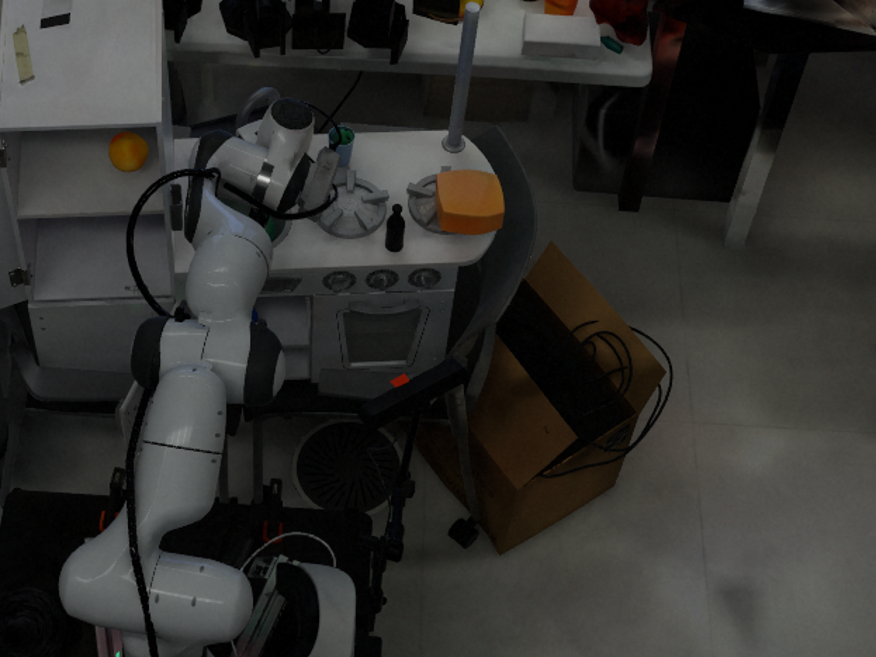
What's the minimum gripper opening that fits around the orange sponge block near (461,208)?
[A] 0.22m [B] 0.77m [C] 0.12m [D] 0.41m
[C]
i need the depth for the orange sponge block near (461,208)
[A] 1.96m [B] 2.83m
[B]
